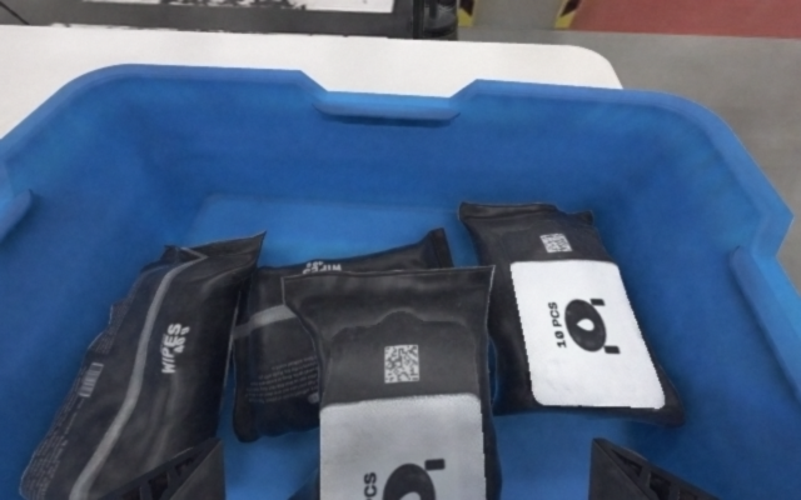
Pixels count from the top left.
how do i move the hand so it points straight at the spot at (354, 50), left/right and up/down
Go 52 mm left and 257 mm up.
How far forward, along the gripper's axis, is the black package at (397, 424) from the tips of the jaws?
It's 10 mm.
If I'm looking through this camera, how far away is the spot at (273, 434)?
Maybe 124 mm.
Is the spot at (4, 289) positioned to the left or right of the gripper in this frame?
I'm going with left.
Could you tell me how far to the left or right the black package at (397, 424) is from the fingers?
Looks like 3 mm left.
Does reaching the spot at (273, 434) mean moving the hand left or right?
left
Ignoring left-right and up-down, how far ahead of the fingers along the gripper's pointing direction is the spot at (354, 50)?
Close to 231 mm.
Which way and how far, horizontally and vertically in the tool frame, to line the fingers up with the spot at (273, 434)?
Go 61 mm left and 34 mm down.
